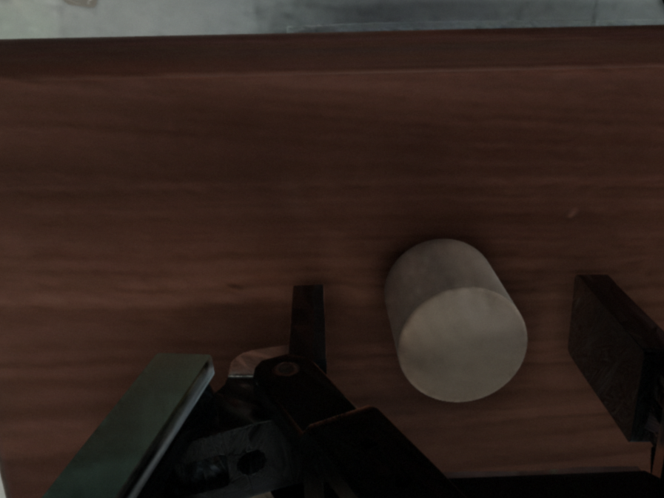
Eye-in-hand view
i need the depth for the wooden cylinder block seen at (466, 342)
(Unit: cm) Digits only. -> 15.1
the surface at (70, 474) or the surface at (307, 331) nearer to camera -> surface at (70, 474)
The surface at (120, 407) and the surface at (600, 283): which one is nearer to the camera? -> surface at (120, 407)
